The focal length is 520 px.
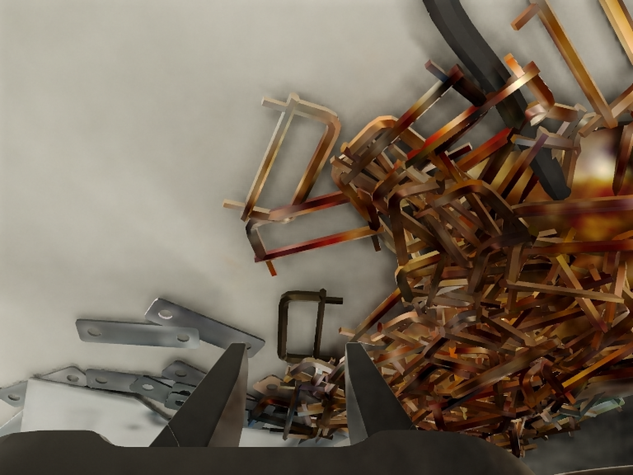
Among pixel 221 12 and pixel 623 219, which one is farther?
pixel 623 219

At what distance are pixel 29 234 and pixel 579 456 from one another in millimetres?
222

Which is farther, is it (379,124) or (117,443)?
(117,443)

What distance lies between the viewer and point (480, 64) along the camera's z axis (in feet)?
0.325

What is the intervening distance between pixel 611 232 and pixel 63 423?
0.192 meters

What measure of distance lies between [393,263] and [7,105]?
100 mm

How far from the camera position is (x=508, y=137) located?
0.111m

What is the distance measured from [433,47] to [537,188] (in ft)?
0.137

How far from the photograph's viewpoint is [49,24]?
10.2 centimetres

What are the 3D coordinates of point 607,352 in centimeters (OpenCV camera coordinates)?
(8.4, 3.3, 15.2)

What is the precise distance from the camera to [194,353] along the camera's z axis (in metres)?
0.171

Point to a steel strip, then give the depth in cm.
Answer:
(229, 333), 16.2 cm

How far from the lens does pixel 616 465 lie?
224mm

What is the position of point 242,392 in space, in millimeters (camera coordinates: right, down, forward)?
(-19, 41, 137)

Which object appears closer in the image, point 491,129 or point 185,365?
point 491,129

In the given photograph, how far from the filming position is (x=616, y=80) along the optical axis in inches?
4.32

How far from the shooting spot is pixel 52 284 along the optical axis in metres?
0.150

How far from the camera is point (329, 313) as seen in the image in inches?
6.24
